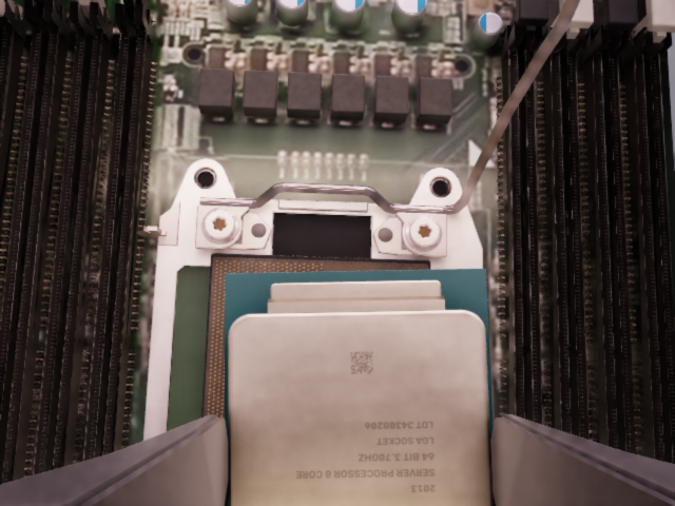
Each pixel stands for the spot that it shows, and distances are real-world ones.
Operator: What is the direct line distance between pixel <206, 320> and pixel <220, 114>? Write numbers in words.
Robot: fifty millimetres
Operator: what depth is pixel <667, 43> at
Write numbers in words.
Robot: one hundred seventy-five millimetres
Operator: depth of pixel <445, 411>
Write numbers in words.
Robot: one hundred nineteen millimetres
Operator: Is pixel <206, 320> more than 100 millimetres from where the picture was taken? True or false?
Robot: true
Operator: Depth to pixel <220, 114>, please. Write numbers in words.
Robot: one hundred seventy-eight millimetres
